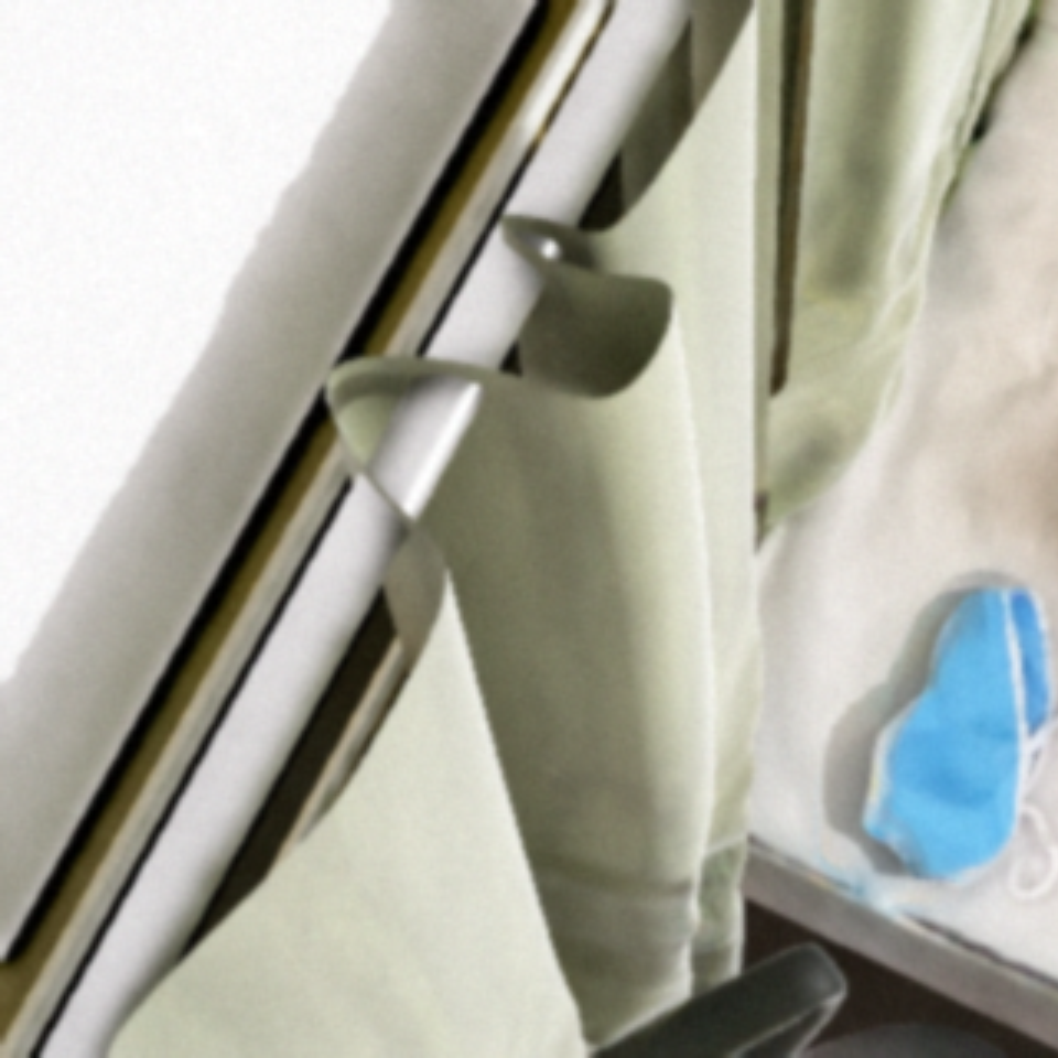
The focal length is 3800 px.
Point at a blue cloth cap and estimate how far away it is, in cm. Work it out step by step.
Pixel: (957, 831)
Edges: (951, 882), (1015, 588)
Apparent size = √((1015 − 951)² + (882 − 588)²) = 301 px
Actual size ≈ 22.7 cm
Depth = focal length × actual size ÷ apparent size = 3800 × 22.7 ÷ 301 = 286.6 cm
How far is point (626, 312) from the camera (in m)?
1.30
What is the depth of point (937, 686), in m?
2.69
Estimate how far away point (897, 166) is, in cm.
199.6
